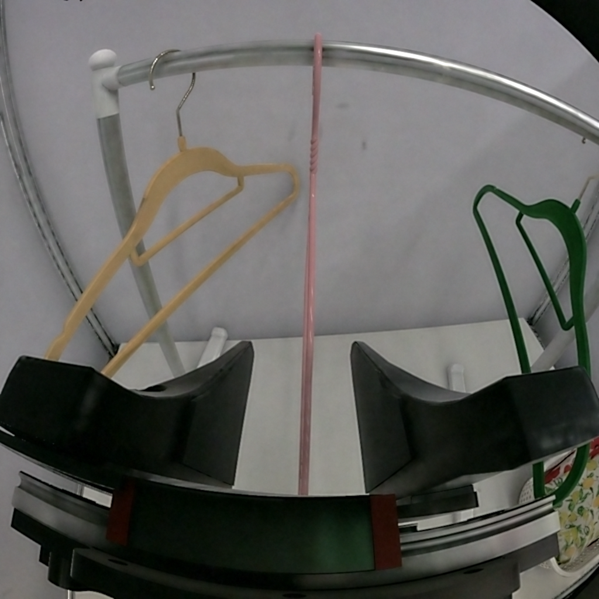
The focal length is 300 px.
In camera coordinates, the green hanger at [568, 215] has a depth of 17.6 cm.
The yellow hanger at [187, 157] is at a depth of 21.8 cm.
The camera sees pixel [400, 572] at a depth of 2.3 cm.
